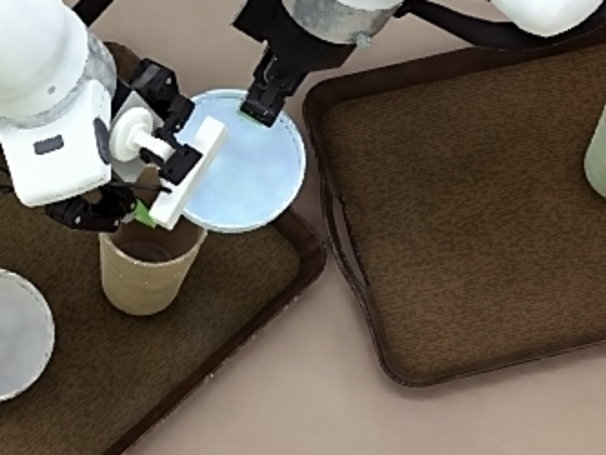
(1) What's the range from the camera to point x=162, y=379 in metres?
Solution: Estimated at 2.17 m.
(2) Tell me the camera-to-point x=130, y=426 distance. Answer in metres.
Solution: Roughly 2.16 m from the viewpoint.
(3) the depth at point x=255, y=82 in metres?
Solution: Close to 1.97 m.
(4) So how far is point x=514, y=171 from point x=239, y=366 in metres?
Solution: Straight line: 0.30 m.
